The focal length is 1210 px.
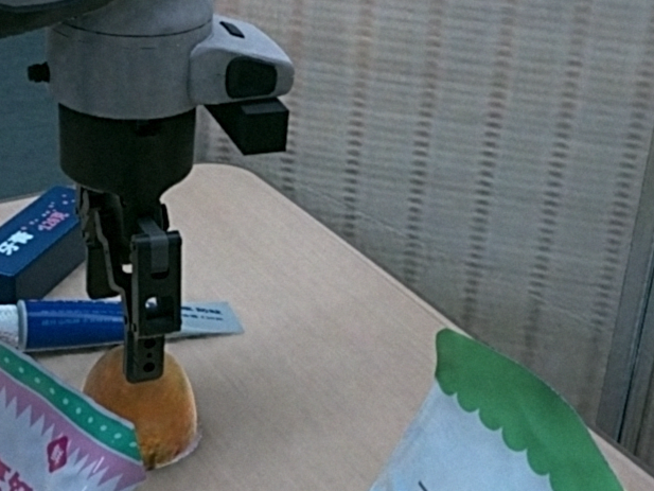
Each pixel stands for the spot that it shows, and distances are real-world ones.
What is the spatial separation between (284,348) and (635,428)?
47.0 centimetres

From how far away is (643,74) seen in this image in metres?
1.05

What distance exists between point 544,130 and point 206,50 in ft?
1.76

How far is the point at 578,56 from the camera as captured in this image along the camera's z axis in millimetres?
1059

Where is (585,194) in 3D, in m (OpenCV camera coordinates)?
(0.241, -0.047, 1.116)

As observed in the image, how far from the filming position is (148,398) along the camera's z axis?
743mm

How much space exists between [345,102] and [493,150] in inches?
5.74

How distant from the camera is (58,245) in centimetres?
92.1

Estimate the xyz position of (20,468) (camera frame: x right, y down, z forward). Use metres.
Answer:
(-0.149, 0.108, 0.601)

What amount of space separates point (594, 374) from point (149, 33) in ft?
2.40

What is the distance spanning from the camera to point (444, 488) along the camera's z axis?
1.874ft

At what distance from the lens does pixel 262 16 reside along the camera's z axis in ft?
3.63

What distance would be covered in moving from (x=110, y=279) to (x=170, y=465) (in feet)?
0.47

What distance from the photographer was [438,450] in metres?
0.58

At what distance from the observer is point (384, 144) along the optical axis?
1.14m

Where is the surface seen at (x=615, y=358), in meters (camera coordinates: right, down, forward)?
(0.284, 0.111, 1.187)

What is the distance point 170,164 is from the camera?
657mm

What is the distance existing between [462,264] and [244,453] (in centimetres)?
45.7
